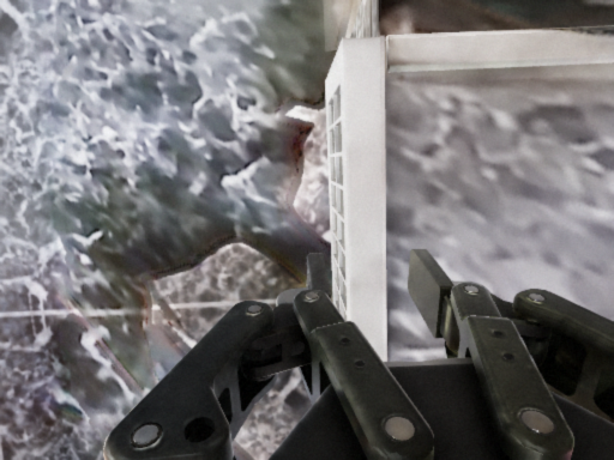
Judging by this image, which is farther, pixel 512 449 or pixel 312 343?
pixel 312 343

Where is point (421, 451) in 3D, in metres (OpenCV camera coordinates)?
(0.019, 0.037, 0.062)

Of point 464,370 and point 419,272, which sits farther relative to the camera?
point 419,272

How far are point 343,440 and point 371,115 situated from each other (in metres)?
0.138

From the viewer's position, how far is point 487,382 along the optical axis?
0.078 meters

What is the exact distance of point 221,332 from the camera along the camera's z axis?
0.103 metres

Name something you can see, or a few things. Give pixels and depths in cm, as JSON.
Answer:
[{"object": "slatted rectangular box", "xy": [361, 212], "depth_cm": 17.9}]

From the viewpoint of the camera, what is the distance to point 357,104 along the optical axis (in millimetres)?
170

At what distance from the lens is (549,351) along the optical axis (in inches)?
4.77

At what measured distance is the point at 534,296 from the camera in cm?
11.5

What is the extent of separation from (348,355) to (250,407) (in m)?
0.042

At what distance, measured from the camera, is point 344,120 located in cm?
17.2

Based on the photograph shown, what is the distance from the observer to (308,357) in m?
0.120

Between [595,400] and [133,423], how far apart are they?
4.56 inches

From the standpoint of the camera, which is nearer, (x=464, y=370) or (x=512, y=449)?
(x=512, y=449)

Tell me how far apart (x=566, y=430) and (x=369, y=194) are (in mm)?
125

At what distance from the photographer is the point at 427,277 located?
0.467ft

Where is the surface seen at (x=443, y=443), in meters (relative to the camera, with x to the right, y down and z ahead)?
(0.026, 0.041, 0.071)
